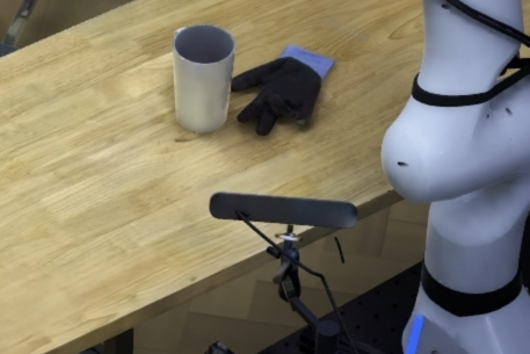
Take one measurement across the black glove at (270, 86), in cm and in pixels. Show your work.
Real span ≈ 11.5 cm
Edges: (240, 73), (314, 105)
Span in pixels = √((314 − 240)² + (105 − 73)²) = 81 px
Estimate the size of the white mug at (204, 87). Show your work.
Real span ≈ 14.5 cm
Edges: (204, 24), (204, 132)
Span in pixels = 132 − 24 = 108 px
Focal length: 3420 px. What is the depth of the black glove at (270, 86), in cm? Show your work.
Depth = focal length × real span ÷ span in pixels = 3420 × 11.5 ÷ 81 = 485.6 cm
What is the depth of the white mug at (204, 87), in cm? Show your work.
Depth = focal length × real span ÷ span in pixels = 3420 × 14.5 ÷ 108 = 459.2 cm
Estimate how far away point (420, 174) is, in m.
3.826
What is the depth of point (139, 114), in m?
4.628
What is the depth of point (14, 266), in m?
4.403
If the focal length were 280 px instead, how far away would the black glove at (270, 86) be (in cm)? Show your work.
Depth = focal length × real span ÷ span in pixels = 280 × 11.5 ÷ 81 = 39.8 cm
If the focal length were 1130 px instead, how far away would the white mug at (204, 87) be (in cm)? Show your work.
Depth = focal length × real span ÷ span in pixels = 1130 × 14.5 ÷ 108 = 151.7 cm
